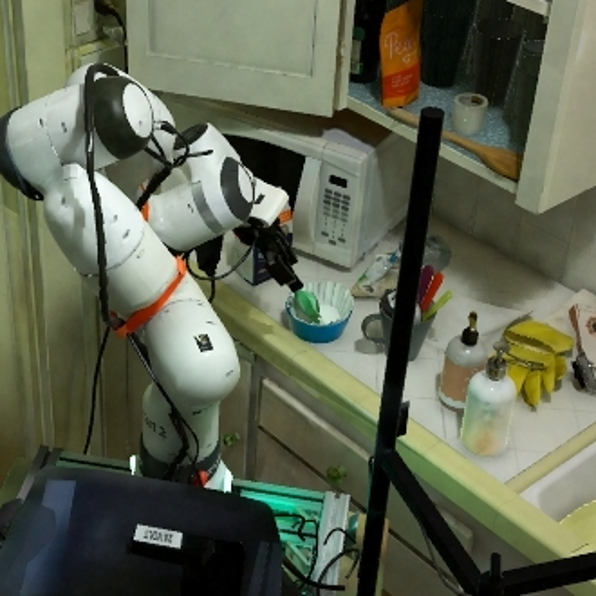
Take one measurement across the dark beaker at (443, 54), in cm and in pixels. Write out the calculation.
Physical size ≈ 15.8 cm
Edge pixels: (441, 88), (448, 0)
Size in pixels = √((448 − 441)² + (88 − 0)²) = 88 px
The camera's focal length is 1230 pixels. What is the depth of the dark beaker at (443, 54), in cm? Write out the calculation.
Depth = focal length × physical size ÷ size in pixels = 1230 × 15.8 ÷ 88 = 220.8 cm
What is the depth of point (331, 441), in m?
2.160
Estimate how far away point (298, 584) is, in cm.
175.7
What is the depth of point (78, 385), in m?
2.855
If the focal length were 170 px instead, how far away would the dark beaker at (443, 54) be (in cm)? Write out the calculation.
Depth = focal length × physical size ÷ size in pixels = 170 × 15.8 ÷ 88 = 30.5 cm
